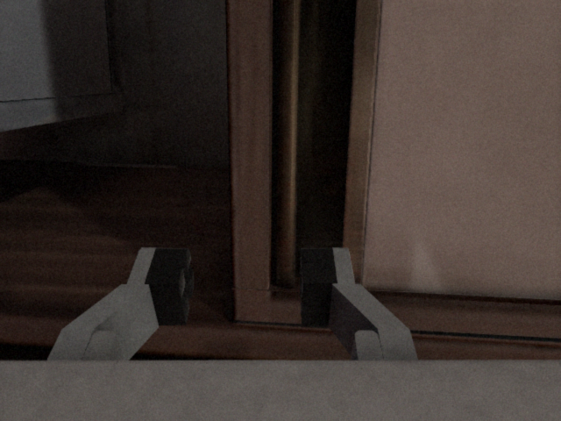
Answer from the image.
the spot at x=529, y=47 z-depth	0.17 meters
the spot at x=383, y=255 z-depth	0.19 meters
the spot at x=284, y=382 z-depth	0.09 meters
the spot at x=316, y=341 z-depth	0.20 meters
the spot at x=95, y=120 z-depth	0.53 meters
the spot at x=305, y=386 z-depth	0.09 meters
